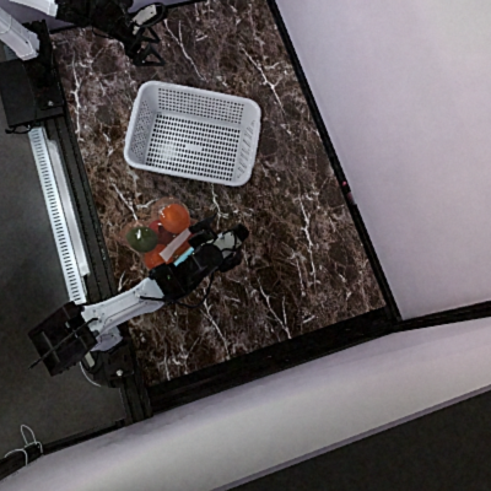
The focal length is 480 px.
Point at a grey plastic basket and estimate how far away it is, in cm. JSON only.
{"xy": [154, 95], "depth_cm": 139.3}
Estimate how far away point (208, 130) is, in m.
1.45
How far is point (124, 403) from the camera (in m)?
1.25
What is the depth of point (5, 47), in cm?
146.5
